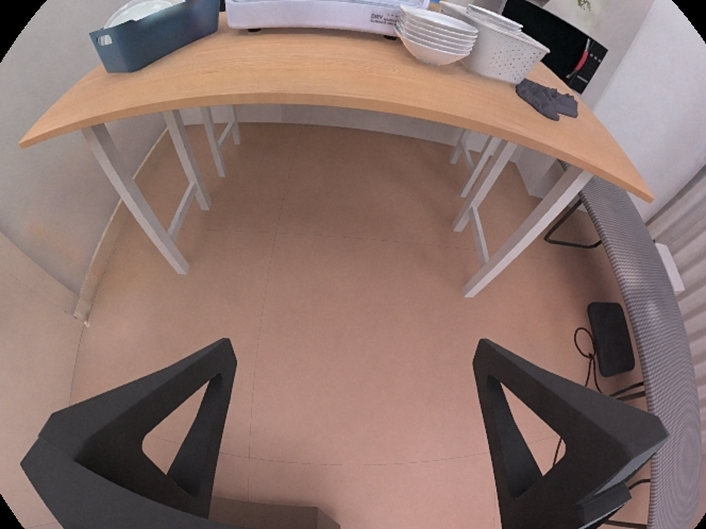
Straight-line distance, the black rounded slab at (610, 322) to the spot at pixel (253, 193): 180.0 centimeters.
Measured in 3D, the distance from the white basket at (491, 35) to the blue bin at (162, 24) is 52.9 centimeters.
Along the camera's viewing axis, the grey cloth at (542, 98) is 35.5 centimeters out.
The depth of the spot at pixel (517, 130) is 29.8 centimeters.
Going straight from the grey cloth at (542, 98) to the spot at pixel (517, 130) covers 16.6 centimeters.
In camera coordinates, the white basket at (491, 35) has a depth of 30.2 centimeters.
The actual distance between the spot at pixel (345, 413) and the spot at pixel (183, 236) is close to 90.9 centimeters.
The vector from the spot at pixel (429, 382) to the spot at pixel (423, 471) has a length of 29.4 centimeters.
